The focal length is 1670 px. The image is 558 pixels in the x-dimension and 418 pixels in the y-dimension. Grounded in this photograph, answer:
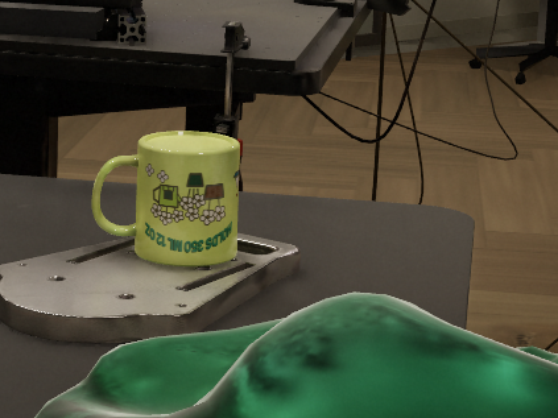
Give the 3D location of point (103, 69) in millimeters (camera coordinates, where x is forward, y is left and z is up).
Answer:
(1738, 184, 146)

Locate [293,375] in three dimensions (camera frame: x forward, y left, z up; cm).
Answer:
(60.3, -0.5, -6.0)

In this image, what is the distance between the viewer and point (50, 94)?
1.820 meters

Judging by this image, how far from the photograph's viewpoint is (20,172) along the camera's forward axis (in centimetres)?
184.6

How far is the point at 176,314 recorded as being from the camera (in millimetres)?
1238

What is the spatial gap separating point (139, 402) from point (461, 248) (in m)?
0.842

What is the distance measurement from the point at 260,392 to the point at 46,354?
2.050 ft

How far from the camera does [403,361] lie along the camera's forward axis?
602mm

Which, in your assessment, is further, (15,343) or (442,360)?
(15,343)

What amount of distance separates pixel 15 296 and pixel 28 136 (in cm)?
59.4

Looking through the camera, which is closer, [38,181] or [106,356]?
[106,356]

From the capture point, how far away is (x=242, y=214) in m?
1.610

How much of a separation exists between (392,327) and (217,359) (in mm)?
137

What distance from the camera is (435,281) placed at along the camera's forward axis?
55.93 inches

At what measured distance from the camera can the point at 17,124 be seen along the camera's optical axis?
1833 millimetres

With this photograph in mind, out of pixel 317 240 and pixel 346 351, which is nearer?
pixel 346 351

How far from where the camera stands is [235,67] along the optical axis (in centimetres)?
172.3
